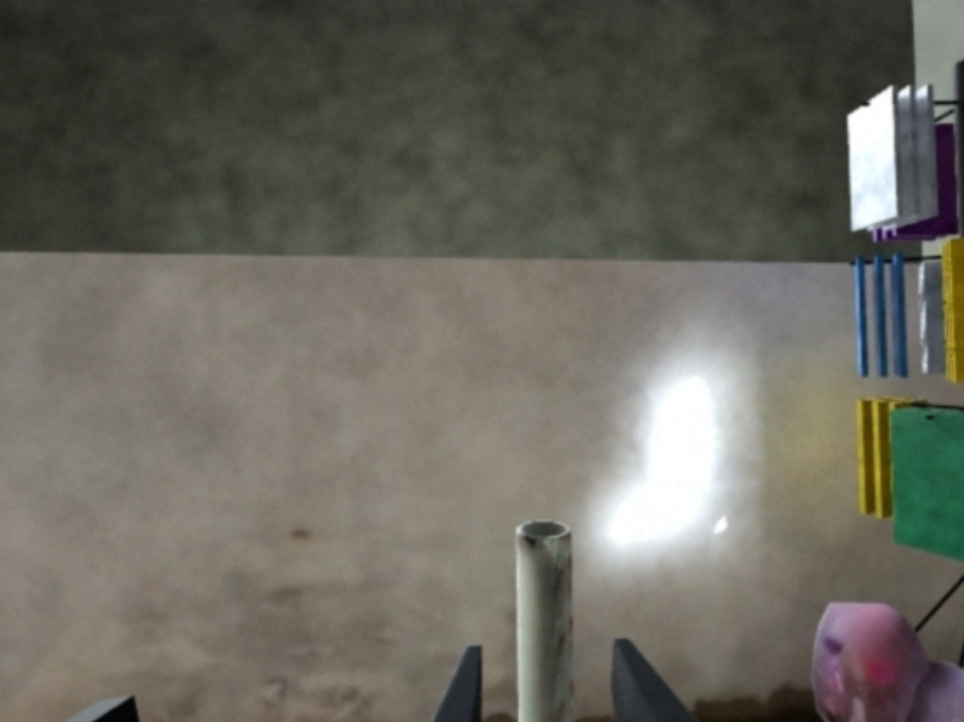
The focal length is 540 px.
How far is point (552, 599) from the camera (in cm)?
14.1
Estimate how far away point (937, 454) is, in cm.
59.4
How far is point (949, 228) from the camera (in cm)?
73.9
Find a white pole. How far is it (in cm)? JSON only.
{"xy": [535, 616], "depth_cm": 14.2}
